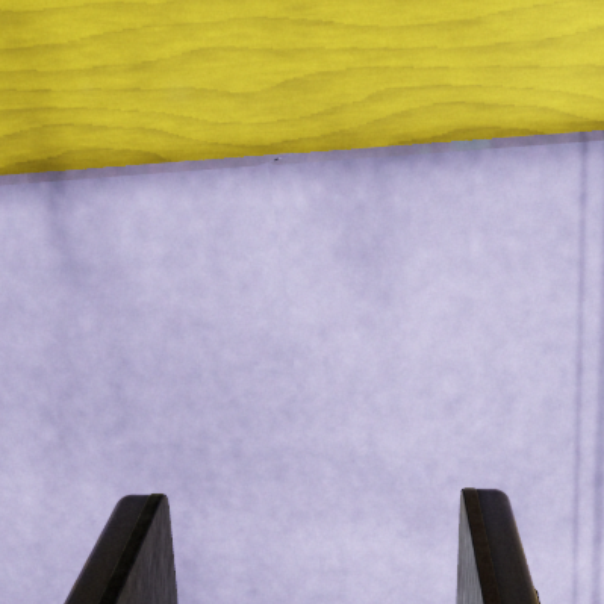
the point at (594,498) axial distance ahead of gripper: 44 millimeters
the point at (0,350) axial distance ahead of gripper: 42 millimeters
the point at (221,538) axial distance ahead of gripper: 45 millimeters
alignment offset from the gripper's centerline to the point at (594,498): 51 millimeters right / 17 millimeters down
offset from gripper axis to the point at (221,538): 22 millimeters left / 27 millimeters down
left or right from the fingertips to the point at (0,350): Left
